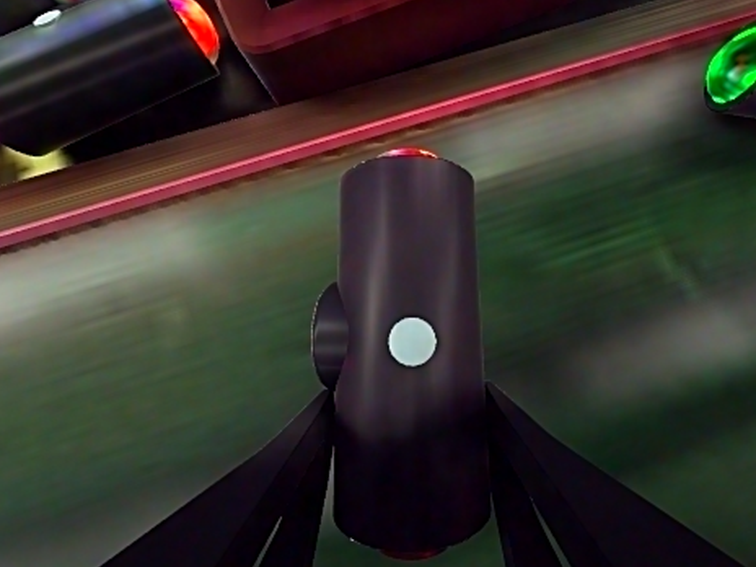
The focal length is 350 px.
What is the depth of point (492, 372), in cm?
17.1
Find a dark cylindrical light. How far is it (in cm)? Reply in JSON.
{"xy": [393, 411], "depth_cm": 8.2}
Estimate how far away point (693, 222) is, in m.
0.188
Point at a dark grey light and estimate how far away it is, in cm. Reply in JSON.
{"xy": [43, 109], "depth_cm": 15.2}
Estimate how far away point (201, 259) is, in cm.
17.6
